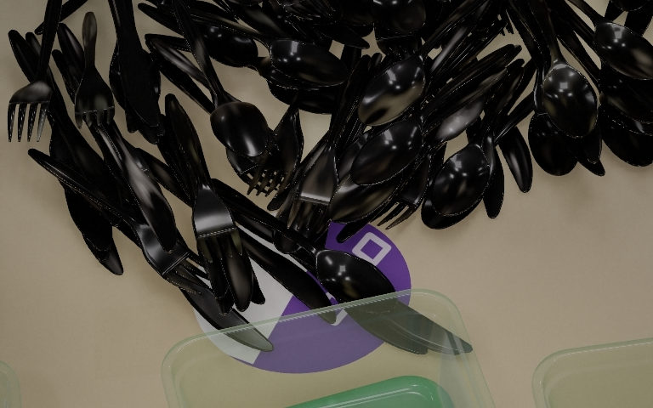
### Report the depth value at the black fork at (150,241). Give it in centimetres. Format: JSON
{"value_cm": 129}

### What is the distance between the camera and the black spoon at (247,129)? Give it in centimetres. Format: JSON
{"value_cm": 130}

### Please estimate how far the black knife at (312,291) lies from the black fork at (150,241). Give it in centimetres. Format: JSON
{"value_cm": 9}

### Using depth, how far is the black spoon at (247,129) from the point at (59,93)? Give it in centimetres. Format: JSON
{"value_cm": 15}

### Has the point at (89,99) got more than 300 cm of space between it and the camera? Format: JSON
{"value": false}

